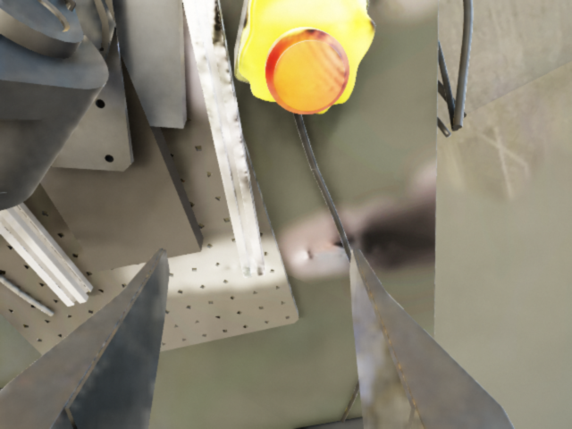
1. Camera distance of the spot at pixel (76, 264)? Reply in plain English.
I'd say 373mm.
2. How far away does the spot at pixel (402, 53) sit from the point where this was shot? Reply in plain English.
About 295mm from the camera.
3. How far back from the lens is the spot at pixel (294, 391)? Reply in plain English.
Depth: 552mm.
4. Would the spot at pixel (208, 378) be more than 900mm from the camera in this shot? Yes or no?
No
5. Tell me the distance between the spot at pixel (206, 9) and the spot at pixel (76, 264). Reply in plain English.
Approximately 272mm.
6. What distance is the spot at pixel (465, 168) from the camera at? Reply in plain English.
It's about 1518mm away.
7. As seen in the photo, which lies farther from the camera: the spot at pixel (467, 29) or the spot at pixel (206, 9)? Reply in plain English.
That would be the spot at pixel (467, 29).
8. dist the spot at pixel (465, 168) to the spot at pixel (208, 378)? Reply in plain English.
I'd say 1360mm.
